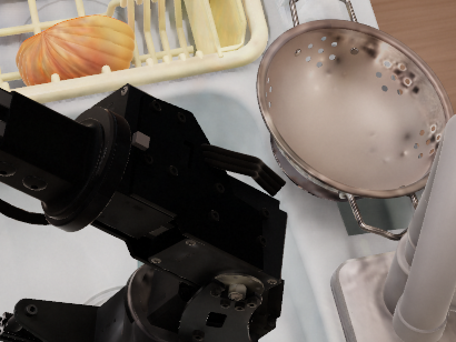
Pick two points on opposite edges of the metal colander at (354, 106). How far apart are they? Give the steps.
Physical size: about 8.9 cm
Endpoints: (300, 187), (399, 40)
Apparent size = sqrt((399 - 300)^2 + (187 - 40)^2) = 177 px
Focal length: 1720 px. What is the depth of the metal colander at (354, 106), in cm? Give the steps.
Distance = focal length * physical size / apparent size = 1720 * 8.9 / 177 = 86.5 cm
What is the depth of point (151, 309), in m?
0.712
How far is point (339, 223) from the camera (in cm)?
82.6
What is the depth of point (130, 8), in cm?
90.1
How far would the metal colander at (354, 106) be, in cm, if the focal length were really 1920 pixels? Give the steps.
Distance = focal length * physical size / apparent size = 1920 * 8.9 / 177 = 96.5 cm
